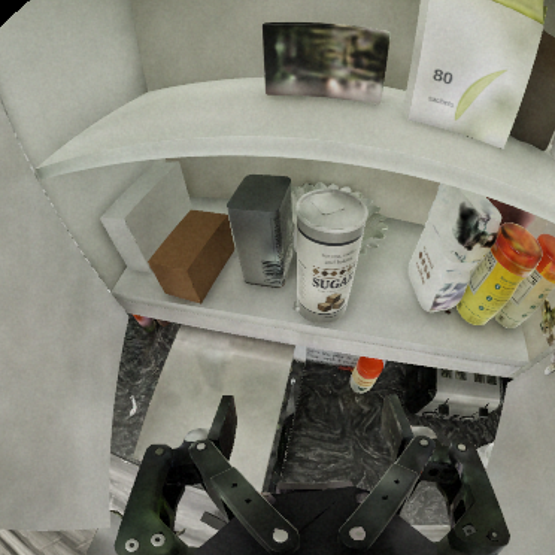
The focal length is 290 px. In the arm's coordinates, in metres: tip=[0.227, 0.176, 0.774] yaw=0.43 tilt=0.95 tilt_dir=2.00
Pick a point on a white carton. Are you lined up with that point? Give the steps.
White carton: pixel (455, 38)
Going straight down, the gripper lands at: (300, 466)
Offset right in the picture ≈ 0.135 m
Offset up in the picture ≈ 0.246 m
Picture right, in the arm's axes = (cos(yaw), sin(yaw)) = (cos(0.43), sin(0.43)) = (0.909, 0.417)
Picture up, in the arm's axes = (-sin(yaw), cos(yaw)) = (-0.417, 0.909)
Move = offset right × picture right + offset up × picture up = 0.135 × (0.909, 0.417) + 0.246 × (-0.417, 0.909) = (0.020, 0.280) m
New position = tip + move = (0.227, 0.176) + (0.020, 0.280) = (0.247, 0.456) m
Distance to move = √(0.020² + 0.280²) = 0.281 m
Lined up (within 0.02 m)? 0.281 ≥ 0.02, so no
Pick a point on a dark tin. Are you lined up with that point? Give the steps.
Dark tin: pixel (311, 70)
Going straight down, the gripper lands at: (300, 466)
Offset right in the picture ≈ 0.004 m
Offset up in the picture ≈ 0.315 m
Picture right, in the arm's axes = (cos(yaw), sin(yaw)) = (cos(0.43), sin(0.43)) = (0.909, 0.417)
Picture up, in the arm's axes = (-sin(yaw), cos(yaw)) = (-0.417, 0.909)
Move = offset right × picture right + offset up × picture up = 0.004 × (0.909, 0.417) + 0.315 × (-0.417, 0.909) = (-0.128, 0.288) m
New position = tip + move = (0.227, 0.176) + (-0.128, 0.288) = (0.099, 0.464) m
Distance to move = √((-0.128)² + 0.288²) = 0.315 m
Lined up (within 0.02 m)? 0.315 ≥ 0.02, so no
